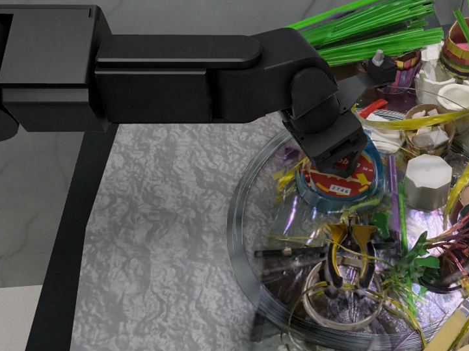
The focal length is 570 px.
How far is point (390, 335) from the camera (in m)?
0.586
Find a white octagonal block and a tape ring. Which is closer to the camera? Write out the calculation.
White octagonal block: at (428, 191), depth ~ 67.7 cm
Tape ring: at (334, 324), depth ~ 58.8 cm
Comparison: 58.8 < 67.7
Closer to the camera: tape ring
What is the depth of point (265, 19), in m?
0.941
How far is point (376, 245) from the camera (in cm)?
66.0
